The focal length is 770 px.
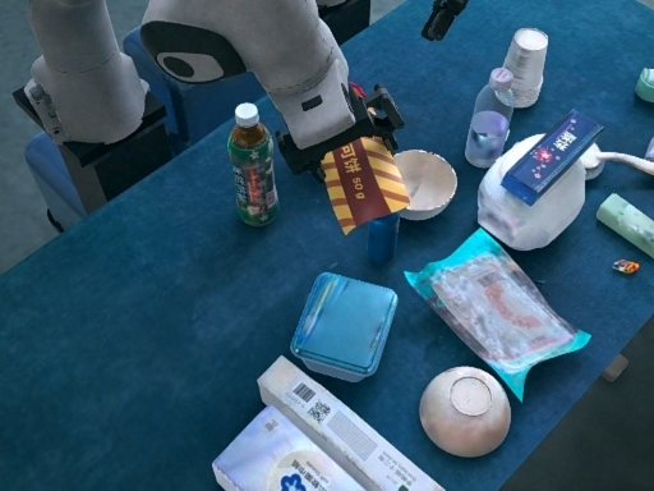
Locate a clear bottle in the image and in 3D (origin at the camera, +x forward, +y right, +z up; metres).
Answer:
(492,110), at (1.127, 0.243, 0.198)

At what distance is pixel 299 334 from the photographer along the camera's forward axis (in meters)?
0.992

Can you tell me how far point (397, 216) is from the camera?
1052 millimetres

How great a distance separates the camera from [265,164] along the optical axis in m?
1.055

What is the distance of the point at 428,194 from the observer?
118.9cm

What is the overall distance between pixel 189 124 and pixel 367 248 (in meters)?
0.481

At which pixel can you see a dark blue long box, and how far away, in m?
(558,152), 1.040 m

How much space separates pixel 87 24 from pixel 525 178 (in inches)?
25.18

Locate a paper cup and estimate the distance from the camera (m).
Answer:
(529, 49), 1.221 m

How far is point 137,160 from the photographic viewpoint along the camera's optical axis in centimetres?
130.2

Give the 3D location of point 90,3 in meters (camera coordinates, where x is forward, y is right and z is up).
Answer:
(1.019, -0.315, 0.322)

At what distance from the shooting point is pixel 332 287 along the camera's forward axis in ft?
3.383

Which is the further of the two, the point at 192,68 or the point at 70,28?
the point at 70,28

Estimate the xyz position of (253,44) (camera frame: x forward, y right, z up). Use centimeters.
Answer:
(70.3, -6.7, 18.4)

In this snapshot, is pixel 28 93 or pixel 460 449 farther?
pixel 28 93

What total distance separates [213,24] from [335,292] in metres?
0.435

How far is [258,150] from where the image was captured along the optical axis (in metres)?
1.029

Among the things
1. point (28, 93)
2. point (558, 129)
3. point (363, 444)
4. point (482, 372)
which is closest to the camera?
point (363, 444)

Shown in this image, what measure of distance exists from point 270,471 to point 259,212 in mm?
411

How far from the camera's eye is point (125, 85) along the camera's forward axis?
47.70 inches
